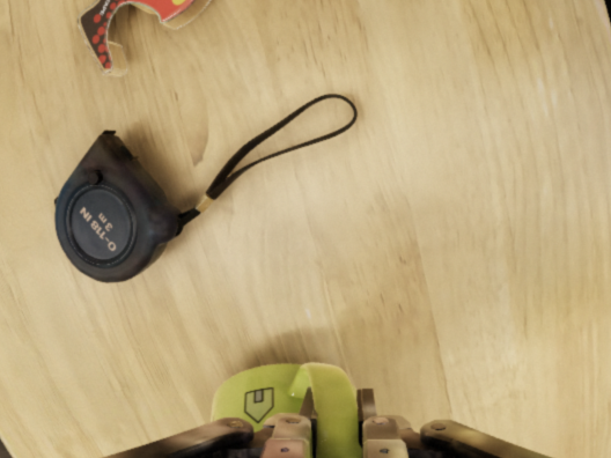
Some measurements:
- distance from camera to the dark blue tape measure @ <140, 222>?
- It's roughly 0.200 m from the lens.
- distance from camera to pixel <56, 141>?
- It's roughly 0.229 m from the lens.
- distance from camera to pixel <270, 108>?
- It's roughly 0.213 m from the lens.
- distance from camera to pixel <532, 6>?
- It's roughly 0.186 m from the lens.
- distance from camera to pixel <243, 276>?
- It's roughly 0.236 m from the lens.
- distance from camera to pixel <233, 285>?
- It's roughly 0.238 m from the lens.
